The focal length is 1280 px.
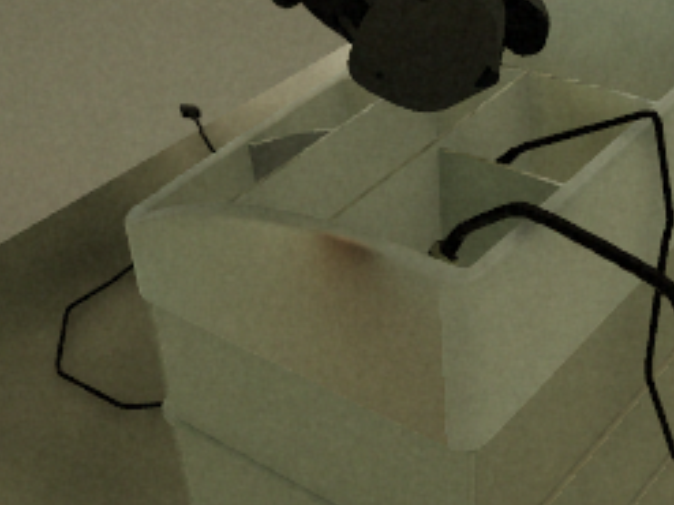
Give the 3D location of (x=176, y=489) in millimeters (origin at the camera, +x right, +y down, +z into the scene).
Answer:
(-85, 126, 692)

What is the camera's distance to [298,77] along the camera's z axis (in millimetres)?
1060

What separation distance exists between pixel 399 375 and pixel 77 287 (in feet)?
1.53

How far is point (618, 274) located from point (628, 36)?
14.5 centimetres

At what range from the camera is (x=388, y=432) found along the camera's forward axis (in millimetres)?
443

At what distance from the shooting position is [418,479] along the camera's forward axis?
445mm

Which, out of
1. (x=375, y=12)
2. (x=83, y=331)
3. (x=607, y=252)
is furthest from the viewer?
(x=83, y=331)

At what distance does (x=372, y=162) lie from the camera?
512mm

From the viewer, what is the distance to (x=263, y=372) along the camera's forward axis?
476 millimetres

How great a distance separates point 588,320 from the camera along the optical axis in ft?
1.50

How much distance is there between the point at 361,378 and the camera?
1.425ft

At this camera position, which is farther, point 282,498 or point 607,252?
point 282,498

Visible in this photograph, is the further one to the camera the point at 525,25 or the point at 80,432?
the point at 80,432

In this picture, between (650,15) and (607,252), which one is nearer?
(607,252)

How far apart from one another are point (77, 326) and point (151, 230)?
357mm

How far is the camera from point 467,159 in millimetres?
449

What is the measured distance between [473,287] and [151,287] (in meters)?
0.16

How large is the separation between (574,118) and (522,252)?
0.362 feet

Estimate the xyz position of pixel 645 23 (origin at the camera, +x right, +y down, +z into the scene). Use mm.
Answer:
(136, -101, 554)

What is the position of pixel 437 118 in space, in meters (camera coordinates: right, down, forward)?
(0.043, -0.056, 0.537)

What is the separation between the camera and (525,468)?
0.46 m

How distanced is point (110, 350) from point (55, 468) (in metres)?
0.10

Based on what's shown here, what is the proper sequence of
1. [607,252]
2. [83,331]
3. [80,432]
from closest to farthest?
[607,252], [80,432], [83,331]
